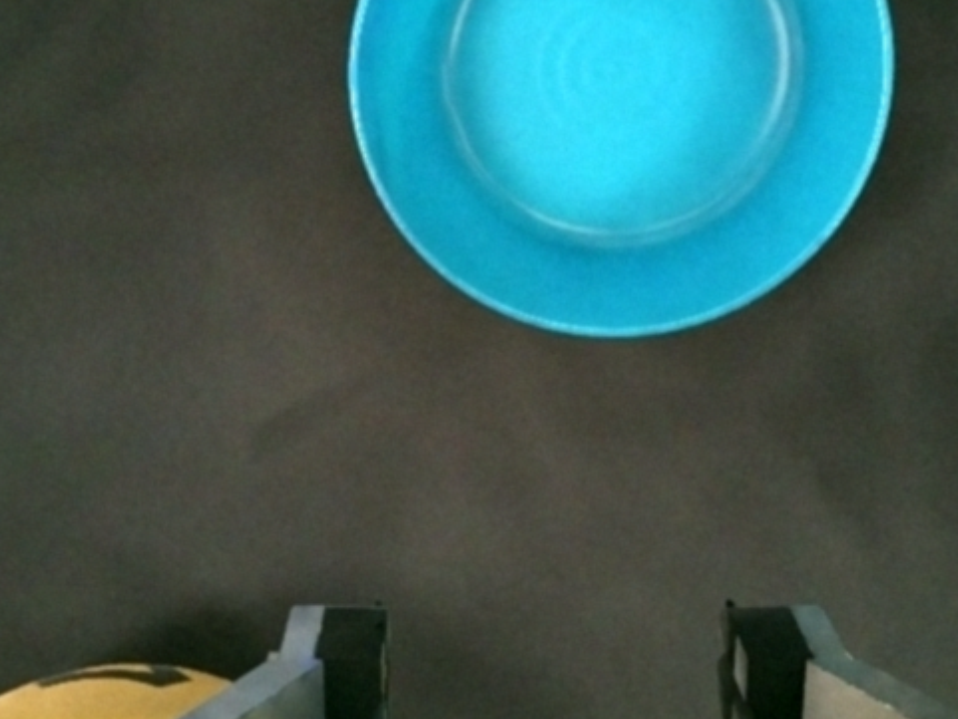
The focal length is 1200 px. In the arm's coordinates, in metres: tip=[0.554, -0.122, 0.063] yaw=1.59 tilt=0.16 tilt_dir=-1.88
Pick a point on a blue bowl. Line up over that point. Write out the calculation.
Blue bowl: at (602, 140)
Going straight down, the gripper lands at: (595, 383)
Error right in the picture ≈ 0.001 m
Error up in the picture ≈ 0.066 m
Picture right, in the arm's axes = (cos(yaw), sin(yaw)) = (cos(1.59), sin(1.59)) = (-0.019, 1.000)
Picture up, in the arm's axes = (-sin(yaw), cos(yaw)) = (-1.000, -0.019)
Move = error right × picture right + error up × picture up = 0.001 × (-0.019, 1.000) + 0.066 × (-1.000, -0.019) = (-0.066, 0.000) m
Goal = tip + move = (0.554, -0.122) + (-0.066, 0.000) = (0.488, -0.122) m
Distance to move = √((-0.066)² + 0.000²) = 0.066 m
Lined up before moving (within 0.02 m)? 0.066 ≥ 0.02, so no
